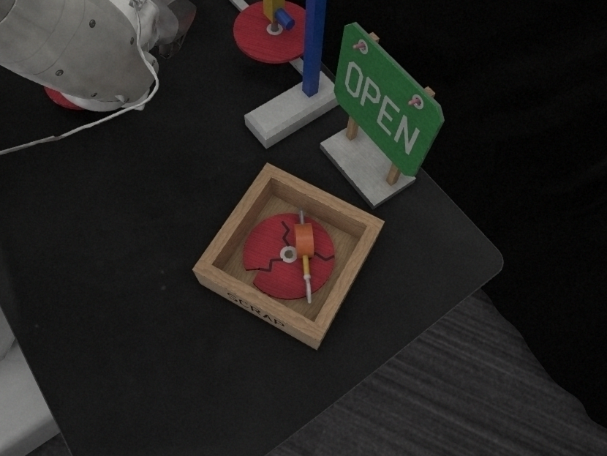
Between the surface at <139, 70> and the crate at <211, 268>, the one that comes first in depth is the surface at <139, 70>.
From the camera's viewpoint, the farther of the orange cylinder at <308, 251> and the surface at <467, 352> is the surface at <467, 352>.
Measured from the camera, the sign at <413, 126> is 53.1 cm away.
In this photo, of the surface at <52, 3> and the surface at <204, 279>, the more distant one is the surface at <204, 279>.
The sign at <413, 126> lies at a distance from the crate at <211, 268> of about 29.3 cm.
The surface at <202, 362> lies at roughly 56.9 cm from the camera.
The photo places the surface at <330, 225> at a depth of 64.4 cm.
